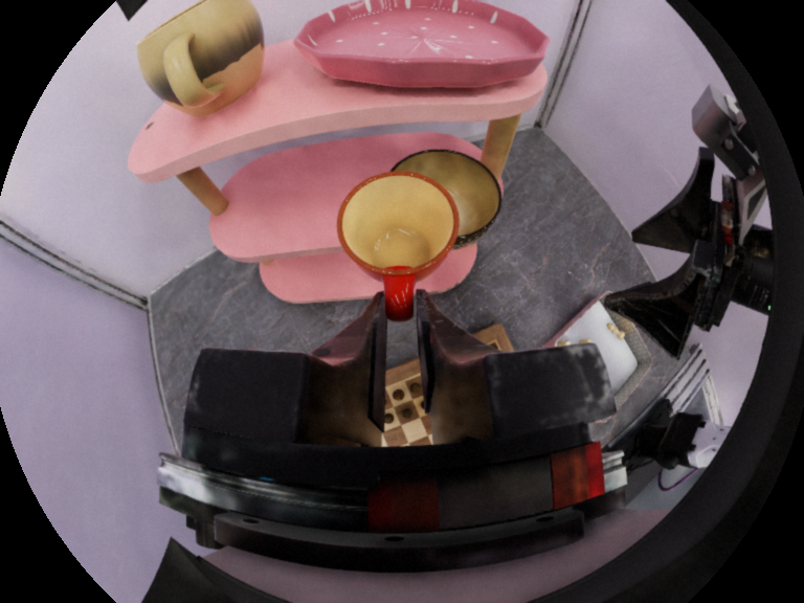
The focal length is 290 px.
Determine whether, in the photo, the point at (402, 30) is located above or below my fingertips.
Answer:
above
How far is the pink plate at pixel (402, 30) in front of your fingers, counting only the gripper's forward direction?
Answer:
20.3 cm
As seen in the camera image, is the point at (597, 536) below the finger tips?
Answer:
yes
